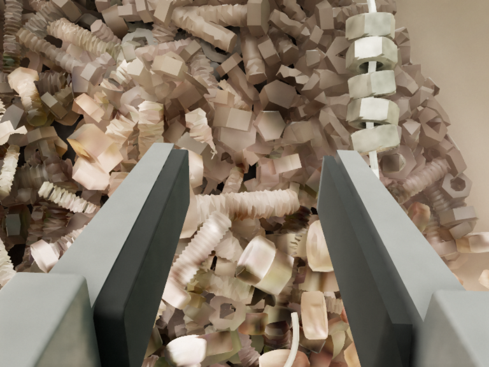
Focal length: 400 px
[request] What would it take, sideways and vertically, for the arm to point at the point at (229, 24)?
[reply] 0.9 cm left, then 2.3 cm up.
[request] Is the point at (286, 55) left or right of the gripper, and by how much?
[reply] 1.2 cm right.
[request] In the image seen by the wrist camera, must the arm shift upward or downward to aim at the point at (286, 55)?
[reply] Up.
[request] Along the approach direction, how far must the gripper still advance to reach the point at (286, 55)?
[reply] 8.3 cm.
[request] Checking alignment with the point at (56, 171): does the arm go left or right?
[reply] Left.
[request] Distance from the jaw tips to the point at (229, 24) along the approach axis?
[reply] 8.5 cm.
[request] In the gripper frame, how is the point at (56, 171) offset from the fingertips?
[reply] 7.0 cm left, then 2.4 cm down, then 5.6 cm forward.
